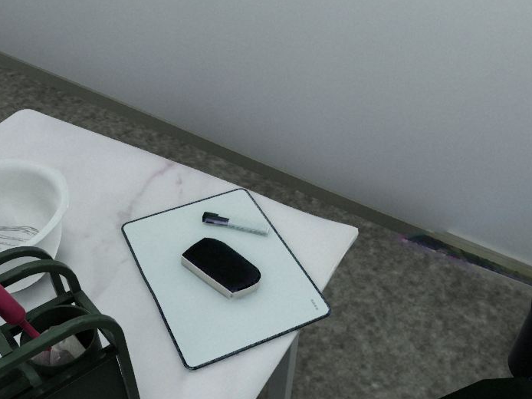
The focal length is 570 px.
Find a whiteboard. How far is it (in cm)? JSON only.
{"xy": [201, 344], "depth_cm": 78.3}
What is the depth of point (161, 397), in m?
0.732
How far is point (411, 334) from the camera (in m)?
1.634
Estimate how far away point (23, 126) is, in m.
1.137
